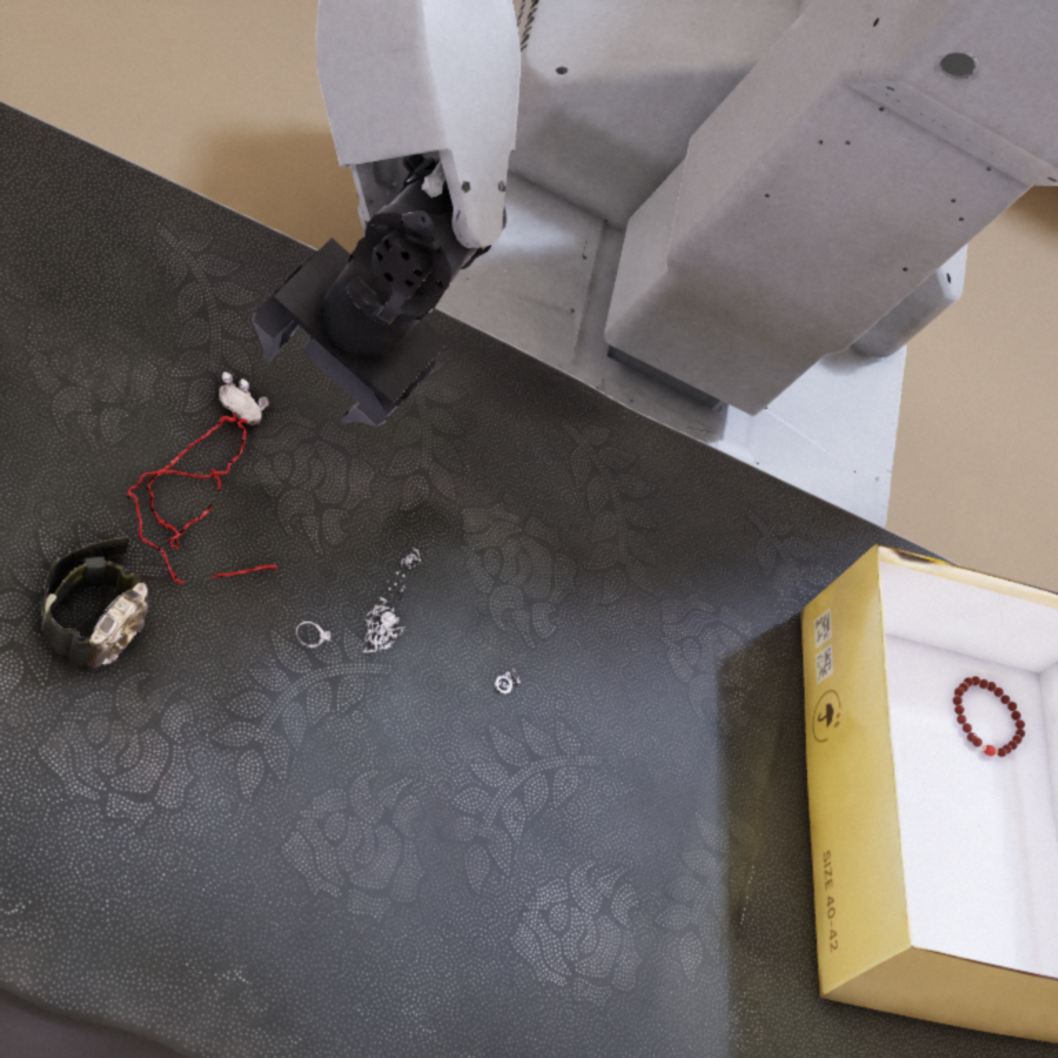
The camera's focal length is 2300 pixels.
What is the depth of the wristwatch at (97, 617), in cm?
150.1
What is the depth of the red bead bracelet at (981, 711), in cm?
183.5
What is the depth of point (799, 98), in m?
1.812
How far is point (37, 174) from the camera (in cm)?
162.2
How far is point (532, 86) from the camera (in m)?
2.052
